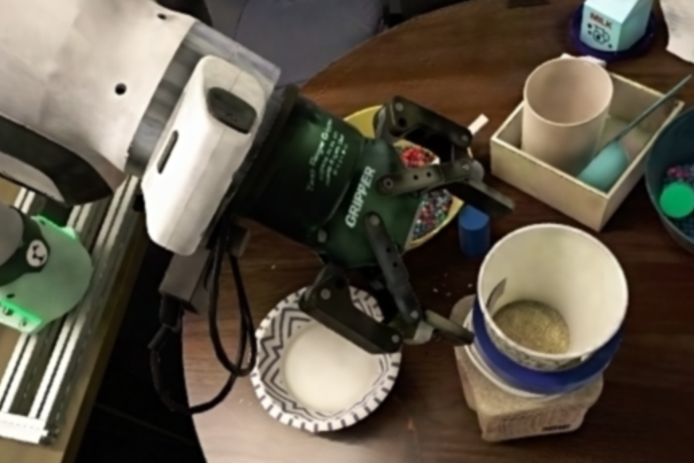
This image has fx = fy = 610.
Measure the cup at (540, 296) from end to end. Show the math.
Actual size: about 8.8 cm
Edge pixels: (484, 321), (618, 262)
Apparent size = sqrt((618 - 484)^2 + (321 - 262)^2) = 146 px
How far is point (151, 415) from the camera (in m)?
1.31
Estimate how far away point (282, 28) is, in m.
1.74
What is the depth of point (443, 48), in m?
0.76
